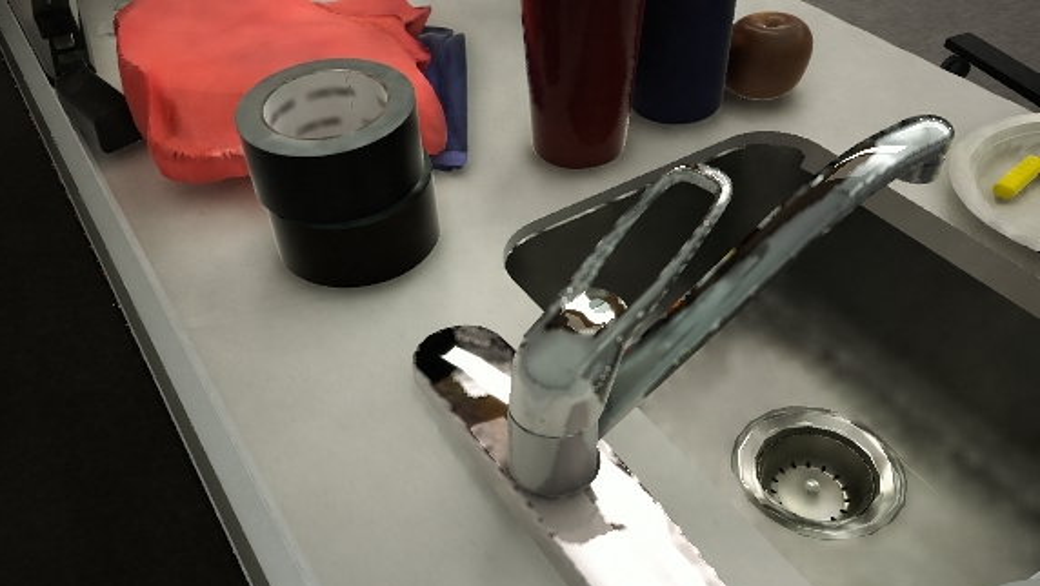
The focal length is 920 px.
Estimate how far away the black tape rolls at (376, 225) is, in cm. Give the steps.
Real size ≈ 10.9 cm
Edges: (283, 263), (436, 202)
Apparent size = sqrt((436 - 283)^2 + (263 - 202)^2) = 165 px
Depth = focal length * real size / apparent size = 920 * 10.9 / 165 = 60.8 cm
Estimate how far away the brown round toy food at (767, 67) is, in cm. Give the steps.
Real size ≈ 6.6 cm
Edges: (763, 99), (776, 11)
Apparent size = sqrt((776 - 763)^2 + (99 - 11)^2) = 89 px
Depth = focal length * real size / apparent size = 920 * 6.6 / 89 = 68.2 cm
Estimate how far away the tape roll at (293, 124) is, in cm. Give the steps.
Real size ≈ 10.8 cm
Edges: (243, 155), (419, 126)
Apparent size = sqrt((419 - 243)^2 + (155 - 126)^2) = 178 px
Depth = focal length * real size / apparent size = 920 * 10.8 / 178 = 55.8 cm
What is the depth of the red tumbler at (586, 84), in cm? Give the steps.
Real size ≈ 7.5 cm
Edges: (527, 84), (634, 84)
Apparent size = 634 - 527 = 107 px
Depth = focal length * real size / apparent size = 920 * 7.5 / 107 = 64.5 cm
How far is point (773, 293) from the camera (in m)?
0.772
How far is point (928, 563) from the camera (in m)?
0.597
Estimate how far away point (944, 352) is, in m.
0.652
